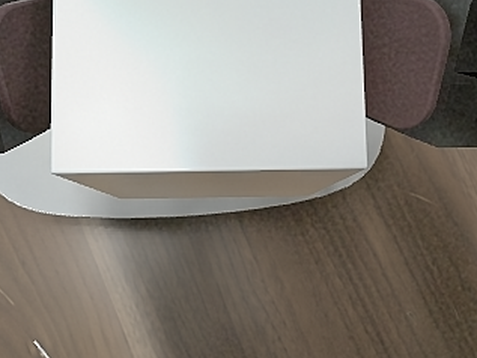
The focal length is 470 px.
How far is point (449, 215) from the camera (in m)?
0.254
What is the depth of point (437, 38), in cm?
9.7
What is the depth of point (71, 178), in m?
0.103
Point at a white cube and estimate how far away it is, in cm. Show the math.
Pixel: (155, 66)
Opposite edges: (52, 38), (360, 33)
Size in the image = √((360 − 52)² + (38 − 33)²) = 308 px
Actual size ≈ 6.5 cm
Depth = focal length × actual size / size in the image = 470 × 6.5 / 308 = 9.9 cm
